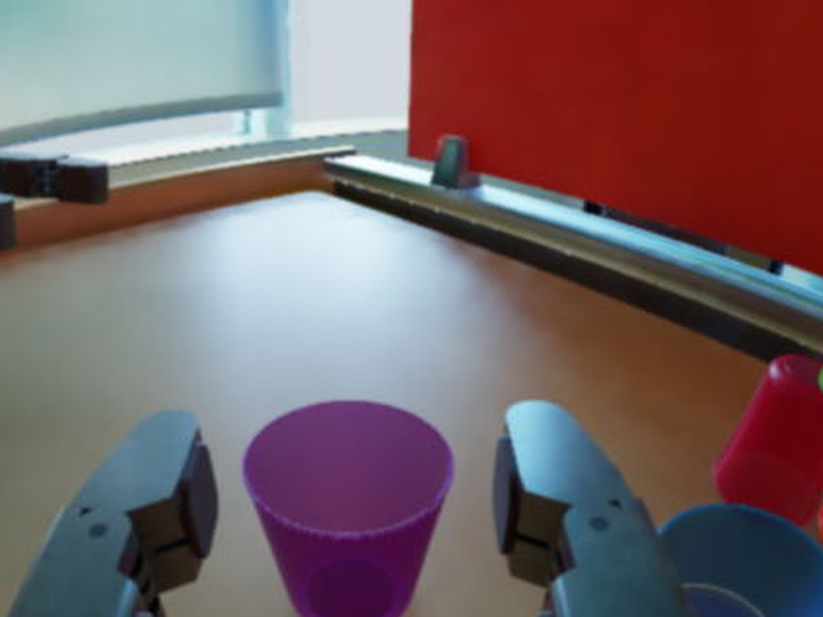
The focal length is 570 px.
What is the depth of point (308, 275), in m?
0.60
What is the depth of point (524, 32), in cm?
60.0
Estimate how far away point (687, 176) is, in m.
0.50
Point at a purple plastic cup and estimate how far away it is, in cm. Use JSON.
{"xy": [374, 470], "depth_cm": 25.0}
